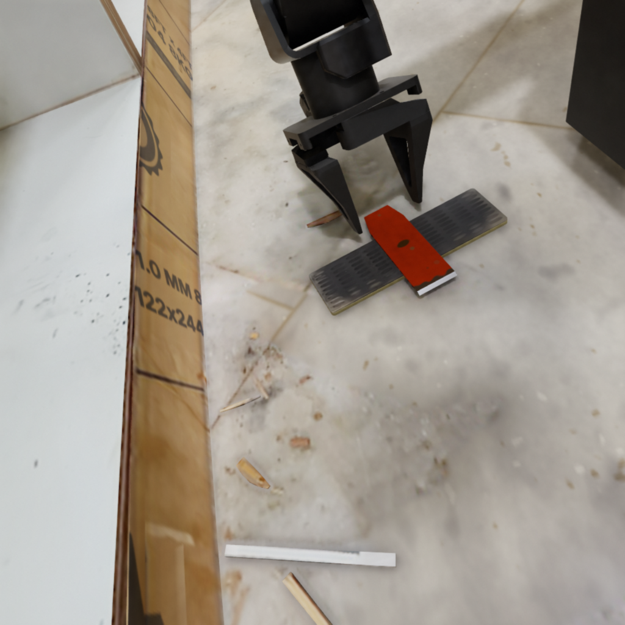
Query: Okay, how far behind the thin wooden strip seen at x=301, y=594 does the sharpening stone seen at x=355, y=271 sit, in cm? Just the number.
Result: 13.0
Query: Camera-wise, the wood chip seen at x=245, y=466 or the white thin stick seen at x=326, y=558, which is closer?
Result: white thin stick
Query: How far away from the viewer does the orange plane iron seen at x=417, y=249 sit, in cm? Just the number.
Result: 42.7
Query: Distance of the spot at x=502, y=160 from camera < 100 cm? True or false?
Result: true
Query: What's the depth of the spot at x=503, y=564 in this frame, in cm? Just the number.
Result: 28.8
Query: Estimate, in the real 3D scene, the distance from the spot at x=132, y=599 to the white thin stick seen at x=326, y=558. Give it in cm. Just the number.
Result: 12.3
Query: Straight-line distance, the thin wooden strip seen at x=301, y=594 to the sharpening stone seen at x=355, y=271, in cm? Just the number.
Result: 24.3
